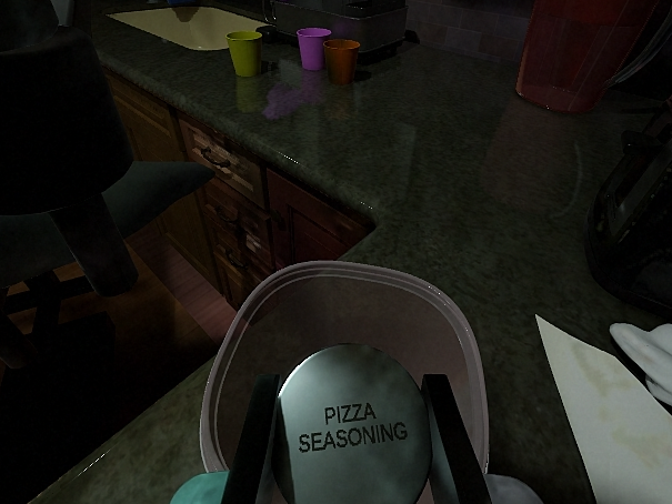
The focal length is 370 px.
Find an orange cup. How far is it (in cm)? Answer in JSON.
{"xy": [339, 57], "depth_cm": 79.6}
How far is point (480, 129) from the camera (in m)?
0.676
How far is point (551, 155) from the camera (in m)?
0.604
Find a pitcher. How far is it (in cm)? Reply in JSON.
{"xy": [579, 33], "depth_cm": 65.2}
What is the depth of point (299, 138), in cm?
63.9
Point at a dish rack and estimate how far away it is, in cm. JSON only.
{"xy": [292, 16], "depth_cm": 100.3}
